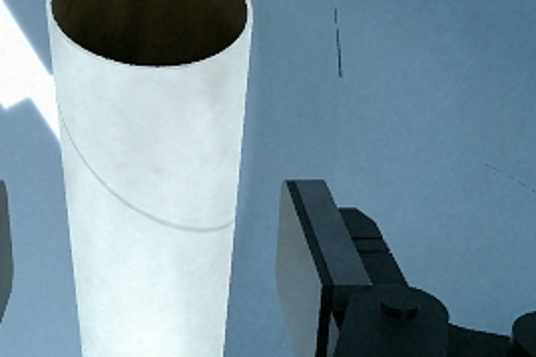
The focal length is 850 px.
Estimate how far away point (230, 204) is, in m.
0.183
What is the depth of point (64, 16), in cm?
17.6
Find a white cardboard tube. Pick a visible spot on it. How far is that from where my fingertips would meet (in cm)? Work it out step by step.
Where the fingertips would meet: at (144, 240), depth ≈ 14.5 cm
White cardboard tube: at (152, 16), depth ≈ 18.9 cm
Ahead = object depth − fingertip depth = 18.9 − 14.5 = 4.4 cm
Right of the fingertips ≈ 0.1 cm
Down from the fingertips ≈ -4.8 cm
Total distance = √(ahead² + right² + down²) = √(4.4² + 0.1² + (-4.8)²) = 6.5 cm
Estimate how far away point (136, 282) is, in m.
0.186
